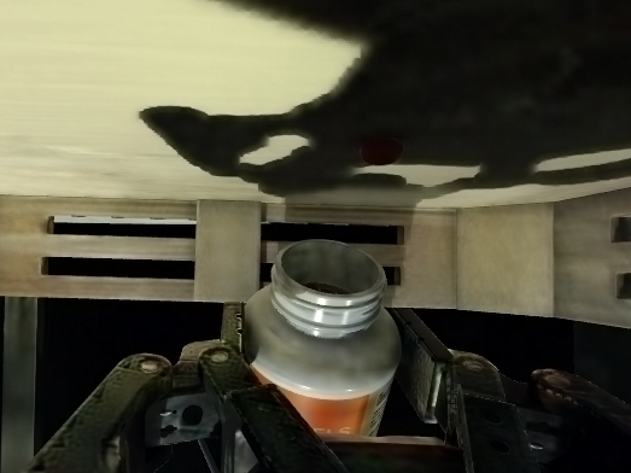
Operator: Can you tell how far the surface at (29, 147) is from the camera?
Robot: The surface at (29, 147) sits about 0.111m away.
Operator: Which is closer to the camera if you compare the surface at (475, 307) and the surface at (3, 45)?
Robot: Going with the surface at (3, 45).
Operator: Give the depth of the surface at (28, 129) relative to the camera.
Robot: Its depth is about 0.095m.
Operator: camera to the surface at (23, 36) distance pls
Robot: Maybe 0.056m.
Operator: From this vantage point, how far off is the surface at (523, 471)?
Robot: 0.085m or so.
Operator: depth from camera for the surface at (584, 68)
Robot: 0.078m, roughly.
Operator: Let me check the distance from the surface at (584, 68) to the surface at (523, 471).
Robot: Roughly 0.067m in a straight line.
